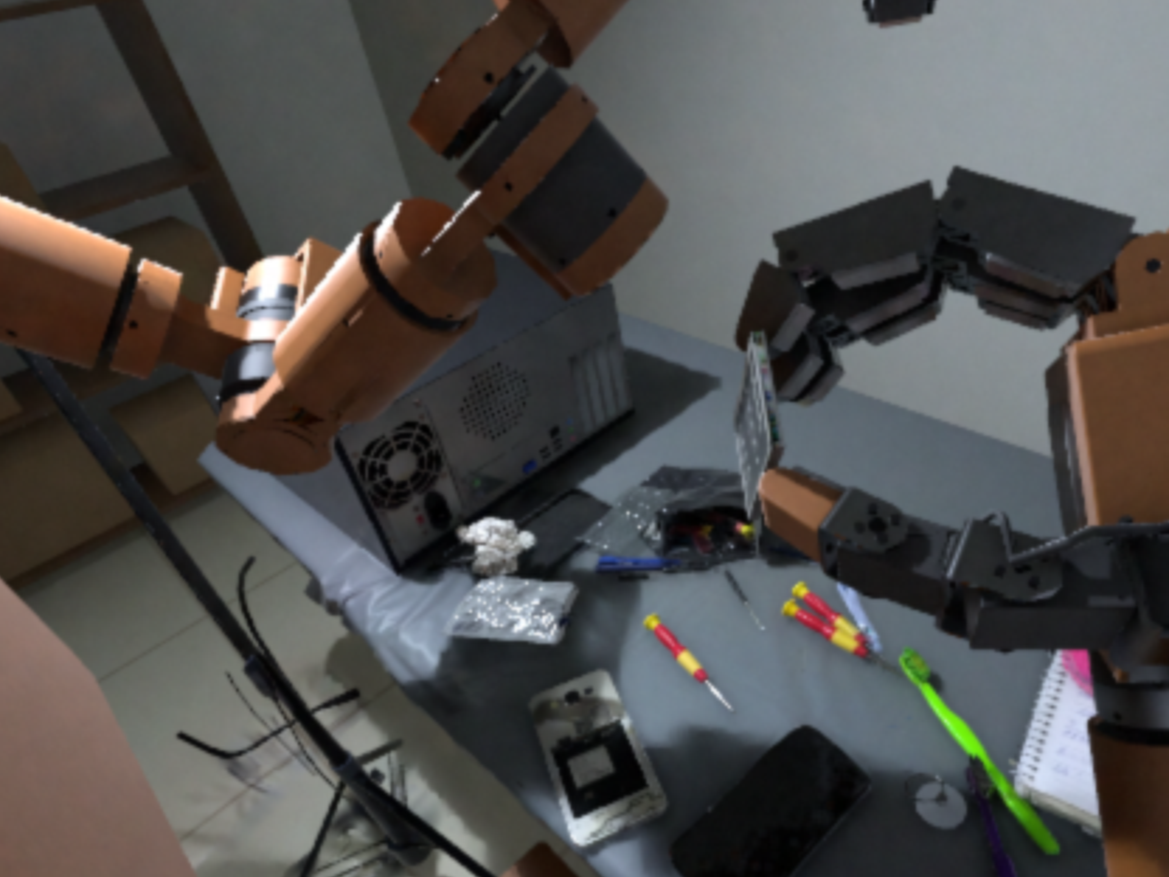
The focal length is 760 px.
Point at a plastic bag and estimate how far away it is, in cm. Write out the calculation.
Pixel: (526, 597)
Edge pixels: (458, 604), (567, 613)
Span in pixels = √((567 − 458)² + (613 − 604)²) = 109 px
Actual span ≈ 10.7 cm
Distance = focal length × actual span ÷ span in pixels = 760 × 10.7 ÷ 109 = 74.6 cm
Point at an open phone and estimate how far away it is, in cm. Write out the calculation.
Pixel: (594, 763)
Edge pixels: (551, 776), (637, 739)
Span in pixels = √((637 − 551)² + (776 − 739)²) = 94 px
Actual span ≈ 7.2 cm
Distance = focal length × actual span ÷ span in pixels = 760 × 7.2 ÷ 94 = 58.2 cm
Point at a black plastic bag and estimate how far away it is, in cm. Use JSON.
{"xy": [712, 490], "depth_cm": 76.9}
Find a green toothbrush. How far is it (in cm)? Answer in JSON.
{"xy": [914, 659], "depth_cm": 61.3}
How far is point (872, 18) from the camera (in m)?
0.44
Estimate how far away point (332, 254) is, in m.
0.55
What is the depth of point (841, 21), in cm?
125.2
